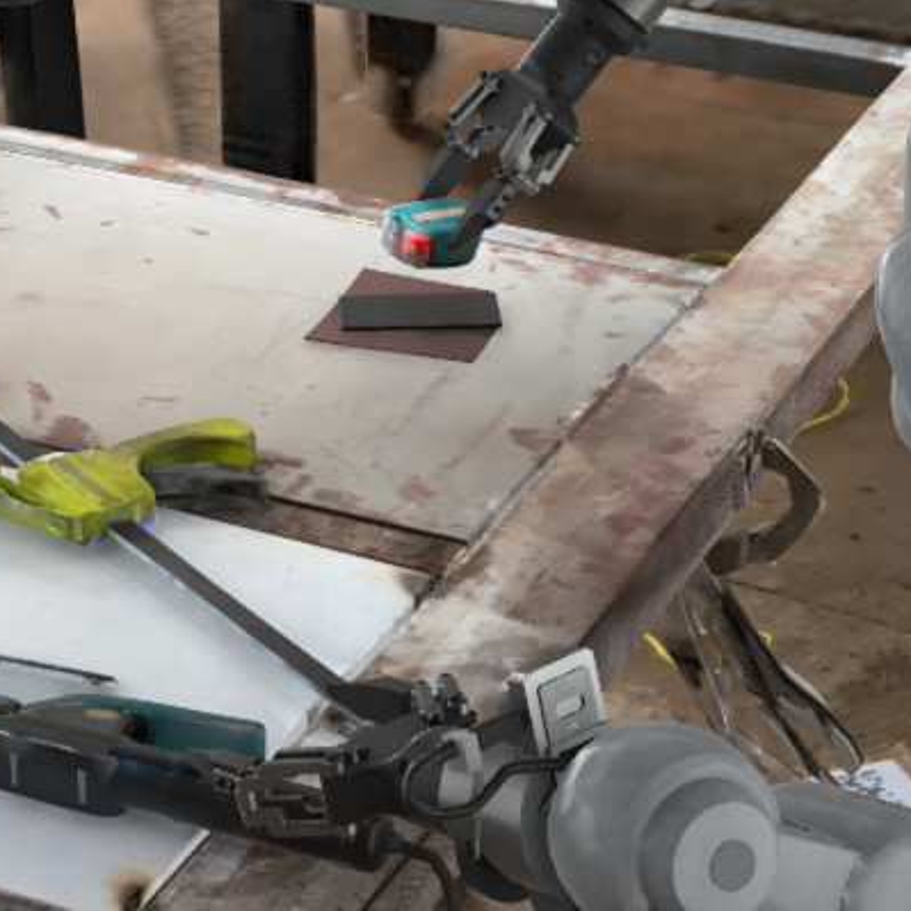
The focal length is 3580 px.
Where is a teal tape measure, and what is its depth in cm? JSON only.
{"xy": [416, 229], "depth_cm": 247.5}
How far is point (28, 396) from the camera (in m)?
2.399
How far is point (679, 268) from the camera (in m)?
2.546
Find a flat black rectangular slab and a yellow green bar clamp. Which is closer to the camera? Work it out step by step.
Flat black rectangular slab: at (439, 313), depth ≈ 247.0 cm
Yellow green bar clamp: at (131, 469), depth ≈ 223.1 cm
Compare the depths: 223.1 < 247.0
Answer: yellow green bar clamp
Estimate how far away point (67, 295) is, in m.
2.536
